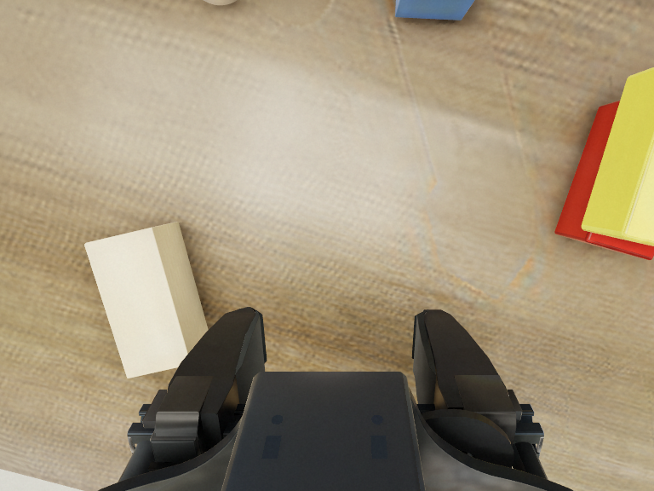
<question>What's the distance to the wooden block seen at (x=132, y=280) from the camera position? Roughly is fine. Answer in a sentence.</question>
<answer>From where the picture was taken, the wooden block seen at (x=132, y=280) is about 0.19 metres away.</answer>
<question>What's the distance to point (x=209, y=249) from the camera position? Roughly is fine. Answer in a sentence.</question>
<answer>From where the picture was taken, point (x=209, y=249) is about 0.22 metres away.</answer>
<question>What's the distance to point (x=354, y=487) from the camera position? Roughly is fine. Answer in a sentence.</question>
<answer>From where the picture was taken, point (x=354, y=487) is about 0.06 metres away.</answer>
<question>What's the distance to point (x=375, y=228) from the camera position? Roughly is fine. Answer in a sentence.</question>
<answer>From where the picture was taken, point (x=375, y=228) is about 0.22 metres away.</answer>
